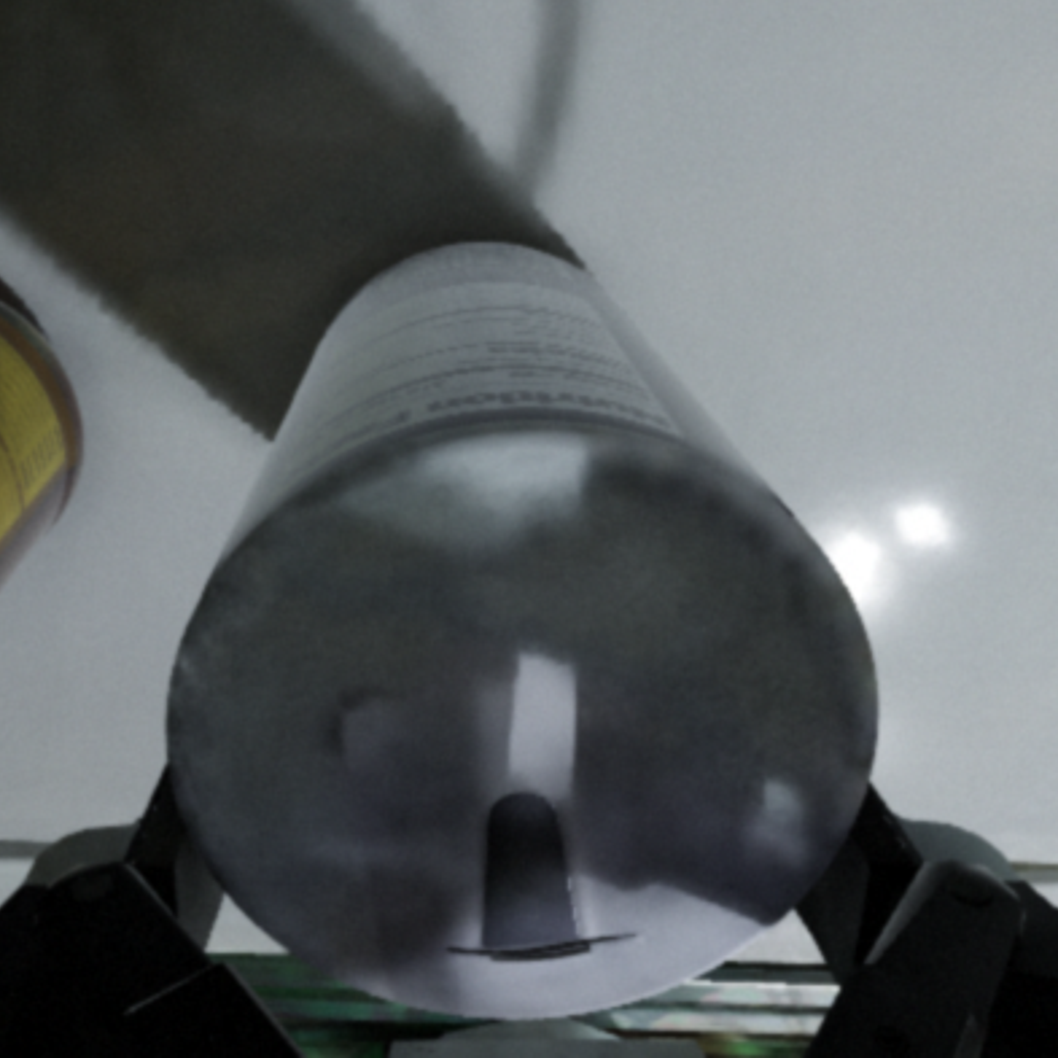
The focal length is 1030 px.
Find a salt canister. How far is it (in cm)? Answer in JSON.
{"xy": [426, 625], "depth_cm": 11.6}
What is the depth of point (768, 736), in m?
0.122
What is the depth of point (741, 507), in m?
0.110
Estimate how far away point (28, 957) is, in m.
0.112
